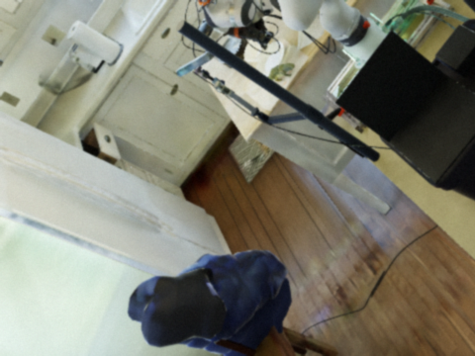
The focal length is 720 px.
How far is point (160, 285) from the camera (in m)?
2.83
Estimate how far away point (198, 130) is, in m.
4.71
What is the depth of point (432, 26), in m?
2.42
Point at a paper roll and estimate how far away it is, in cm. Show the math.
Position in the image: (103, 44)
Endpoints: (70, 28), (117, 56)
Size in the image = √((117 − 70)² + (56 − 28)²) = 55 px
True size ≈ 30.5 cm
Depth = focal length × true size ÷ size in the image = 720 × 30.5 ÷ 55 = 399.3 cm
